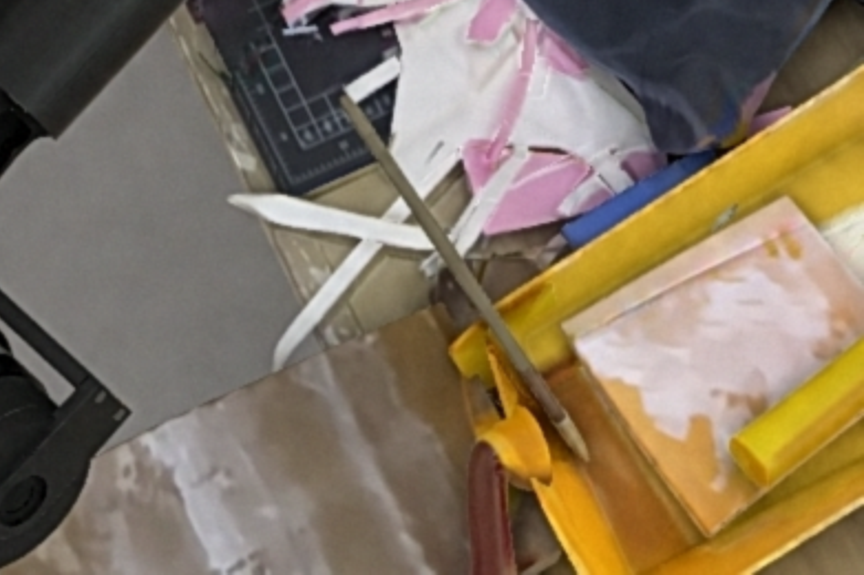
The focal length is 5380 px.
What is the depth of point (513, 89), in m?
2.472
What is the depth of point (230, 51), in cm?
248.8
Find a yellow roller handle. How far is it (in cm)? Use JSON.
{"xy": [831, 388], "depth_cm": 237.9}
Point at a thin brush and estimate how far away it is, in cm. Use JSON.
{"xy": [359, 124], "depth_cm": 235.3}
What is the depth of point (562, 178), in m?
2.458
